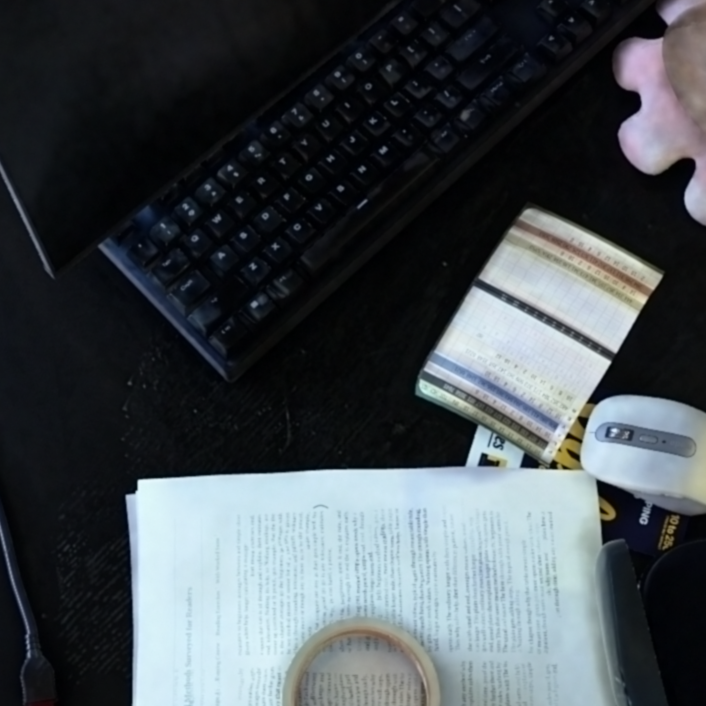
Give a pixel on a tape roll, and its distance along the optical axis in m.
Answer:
[317,647], 1.034 m

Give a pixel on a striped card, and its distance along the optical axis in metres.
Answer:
(497, 373), 1.110 metres

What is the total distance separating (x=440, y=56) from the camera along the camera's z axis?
3.785ft

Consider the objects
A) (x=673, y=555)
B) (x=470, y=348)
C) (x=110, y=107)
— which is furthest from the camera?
(x=470, y=348)

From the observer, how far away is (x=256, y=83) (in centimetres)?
104.9

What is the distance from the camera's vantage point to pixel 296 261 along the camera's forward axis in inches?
43.80

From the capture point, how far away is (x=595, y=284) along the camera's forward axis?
44.62 inches

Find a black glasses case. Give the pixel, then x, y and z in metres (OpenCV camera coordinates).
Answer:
(705, 627), at (0.198, 0.154, 1.016)

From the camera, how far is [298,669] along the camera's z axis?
3.377ft

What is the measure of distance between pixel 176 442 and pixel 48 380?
0.092m

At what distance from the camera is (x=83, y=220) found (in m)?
1.016

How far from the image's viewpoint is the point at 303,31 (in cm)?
104.5

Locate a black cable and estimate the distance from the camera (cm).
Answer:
[41,698], 104.4 cm

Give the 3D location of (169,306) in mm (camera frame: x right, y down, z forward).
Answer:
(-114, -29, 1107)

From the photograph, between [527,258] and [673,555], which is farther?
[527,258]

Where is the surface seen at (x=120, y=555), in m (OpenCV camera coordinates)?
(-0.141, 0.123, 1.084)

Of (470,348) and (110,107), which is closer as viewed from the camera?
(110,107)

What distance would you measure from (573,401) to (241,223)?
0.235m

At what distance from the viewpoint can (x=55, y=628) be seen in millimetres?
1069

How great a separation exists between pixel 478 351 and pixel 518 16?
232 mm

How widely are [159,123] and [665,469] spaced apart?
35.9cm
